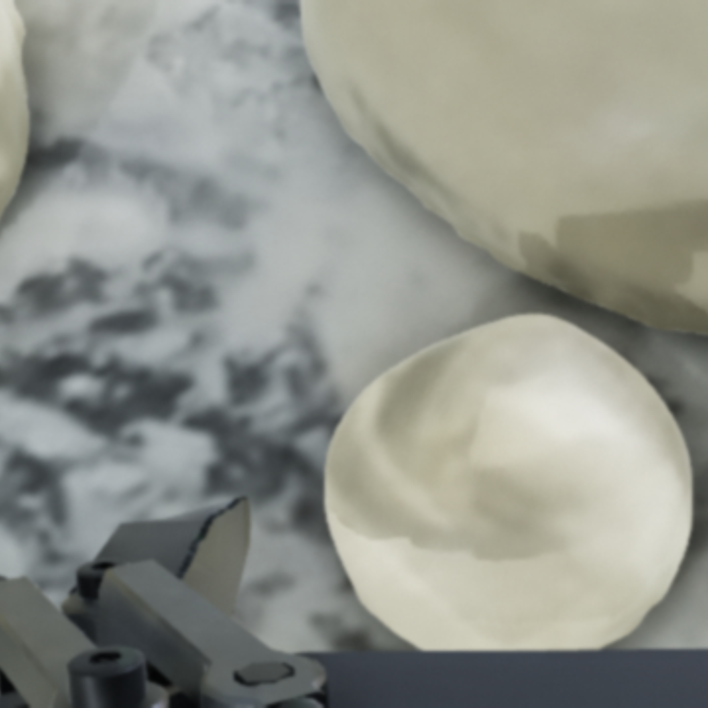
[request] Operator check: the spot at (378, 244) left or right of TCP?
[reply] Left.
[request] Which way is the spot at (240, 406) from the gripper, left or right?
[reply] Left.
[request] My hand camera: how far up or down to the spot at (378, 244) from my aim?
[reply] Up: 4cm.
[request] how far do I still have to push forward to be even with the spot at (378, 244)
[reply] 5cm.
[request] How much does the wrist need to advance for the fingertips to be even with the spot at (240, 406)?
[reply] 3cm.
